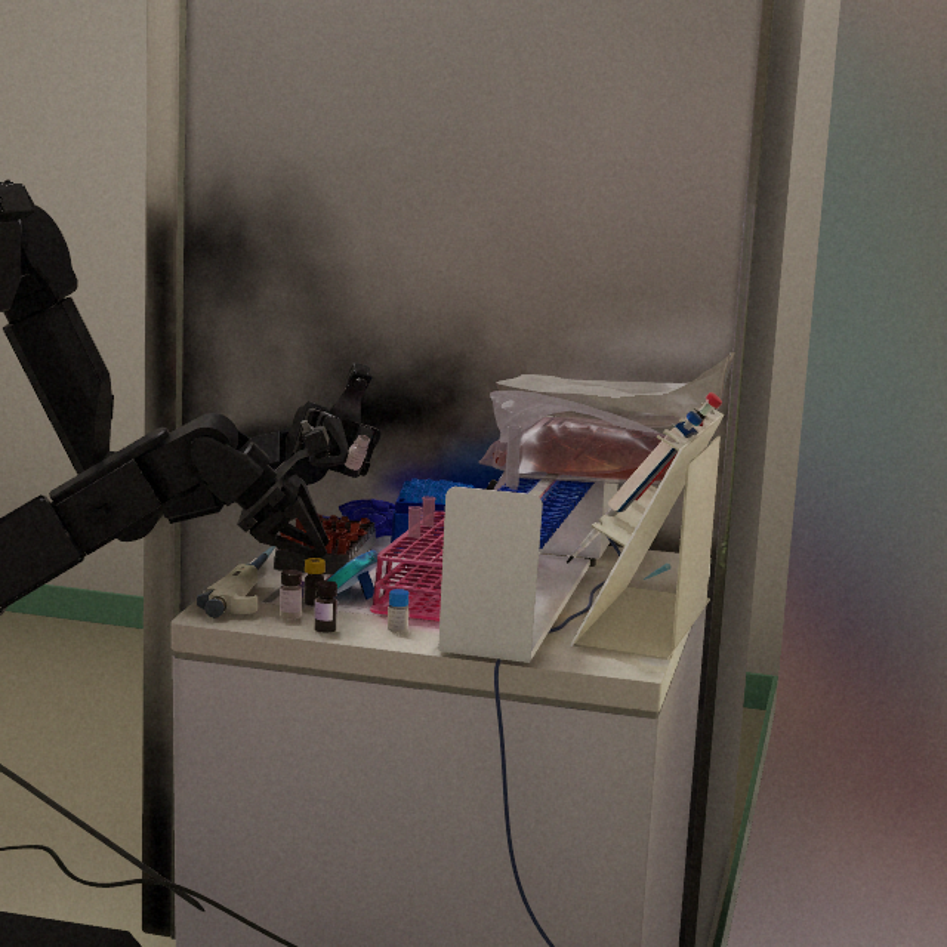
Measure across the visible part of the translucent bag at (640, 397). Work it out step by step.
True size ≈ 27.7 cm
Endpoints: (494, 413), (723, 389)
Size in pixels = √((723 − 494)² + (413 − 389)²) = 230 px
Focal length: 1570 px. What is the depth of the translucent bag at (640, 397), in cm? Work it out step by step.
Depth = focal length × true size / size in pixels = 1570 × 27.7 / 230 = 189.1 cm
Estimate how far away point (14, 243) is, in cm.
200.9
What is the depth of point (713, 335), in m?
2.093
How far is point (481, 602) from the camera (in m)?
1.614
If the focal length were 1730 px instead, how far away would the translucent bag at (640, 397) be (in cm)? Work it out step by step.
Depth = focal length × true size / size in pixels = 1730 × 27.7 / 230 = 208.4 cm
